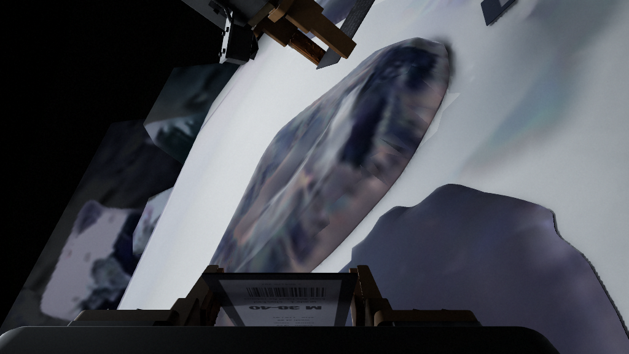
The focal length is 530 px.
**Question:** what depth is point (x=496, y=262) at
**Answer:** Around 30.6 cm

**Question:** How far is point (x=457, y=41) from where the picture was taken?
**Answer:** Around 56.1 cm

**Question:** For this image, determine the depth of point (x=196, y=267).
**Answer:** Around 98.1 cm

**Question:** Is point (x=505, y=244) nearer than 20 cm to the camera or not?
**Answer:** No

**Question:** distance from point (x=457, y=41) to point (x=605, y=350)?
**Answer:** Around 39.9 cm

**Question:** Let me know the depth of point (x=605, y=350).
**Answer:** Around 22.8 cm

